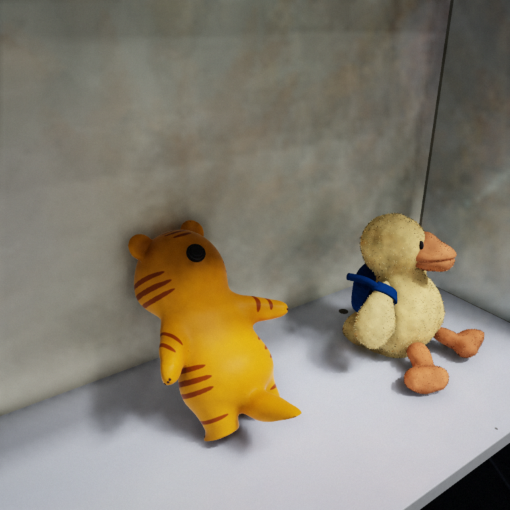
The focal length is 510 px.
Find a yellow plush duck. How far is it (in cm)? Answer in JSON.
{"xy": [397, 277], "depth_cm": 37.7}
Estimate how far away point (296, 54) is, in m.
0.371
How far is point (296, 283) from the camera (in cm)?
46.0
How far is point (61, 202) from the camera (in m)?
0.314
